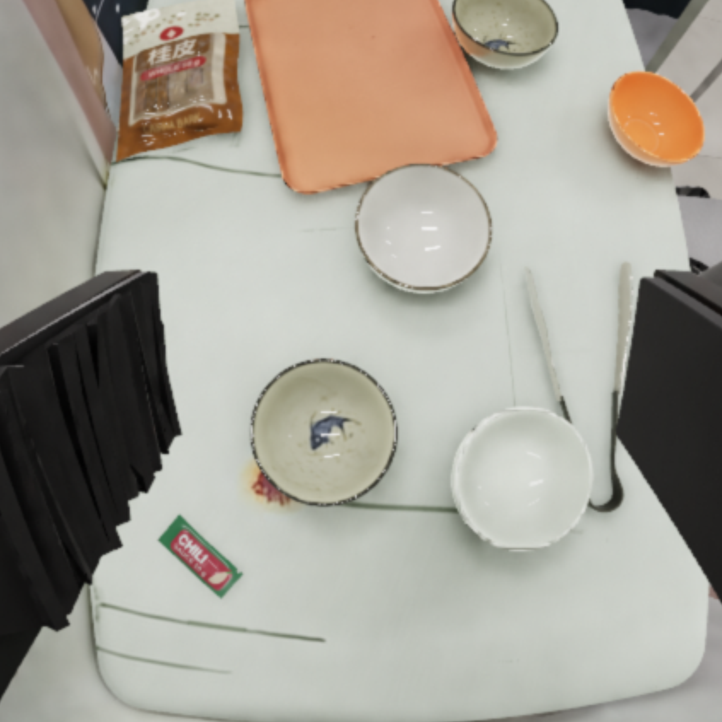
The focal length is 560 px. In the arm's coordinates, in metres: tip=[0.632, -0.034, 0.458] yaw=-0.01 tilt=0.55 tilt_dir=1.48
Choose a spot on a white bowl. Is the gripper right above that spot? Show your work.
White bowl: pixel (521, 461)
Going straight down, the gripper lands at: (370, 429)
Offset right in the image: about 0.131 m
Offset up in the image: about -0.029 m
Image right, in the arm's axes = (cos(yaw), sin(yaw)) = (cos(-0.01), sin(-0.01)) = (1.000, -0.010)
Image up, in the arm's axes = (-sin(yaw), cos(yaw)) = (0.010, 1.000)
Move = offset right * image right + offset up * image up = 0.131 * (1.000, -0.010) + (-0.029) * (0.010, 1.000) = (0.131, -0.030) m
New position = tip + move = (0.632, -0.034) + (0.131, -0.030) = (0.763, -0.064) m
Length of the move = sqrt(0.131^2 + (-0.030)^2) = 0.134 m
Lined up (within 0.02 m)? 0.134 >= 0.02, so no
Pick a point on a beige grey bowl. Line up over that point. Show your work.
Beige grey bowl: pixel (294, 434)
Going straight down, the gripper lands at: (370, 429)
Offset right in the image: about -0.066 m
Offset up in the image: about -0.005 m
Image right, in the arm's axes = (cos(yaw), sin(yaw)) = (cos(-0.01), sin(-0.01)) = (1.000, -0.010)
Image up, in the arm's axes = (-sin(yaw), cos(yaw)) = (0.010, 1.000)
Move = offset right * image right + offset up * image up = -0.066 * (1.000, -0.010) + (-0.005) * (0.010, 1.000) = (-0.066, -0.004) m
New position = tip + move = (0.632, -0.034) + (-0.066, -0.004) = (0.566, -0.038) m
Length of the move = sqrt((-0.066)^2 + (-0.004)^2) = 0.066 m
Lined up before moving (within 0.02 m)? 0.066 >= 0.02, so no
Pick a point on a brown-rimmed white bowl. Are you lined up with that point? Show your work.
Brown-rimmed white bowl: pixel (437, 226)
Going straight down, the gripper lands at: (370, 429)
Offset right in the image: about 0.060 m
Offset up in the image: about 0.186 m
Image right, in the arm's axes = (cos(yaw), sin(yaw)) = (cos(-0.01), sin(-0.01)) = (1.000, -0.010)
Image up, in the arm's axes = (-sin(yaw), cos(yaw)) = (0.010, 1.000)
Move = offset right * image right + offset up * image up = 0.060 * (1.000, -0.010) + 0.186 * (0.010, 1.000) = (0.062, 0.185) m
New position = tip + move = (0.632, -0.034) + (0.062, 0.185) = (0.694, 0.151) m
Length of the move = sqrt(0.062^2 + 0.185^2) = 0.195 m
Lined up (within 0.02 m)? 0.195 >= 0.02, so no
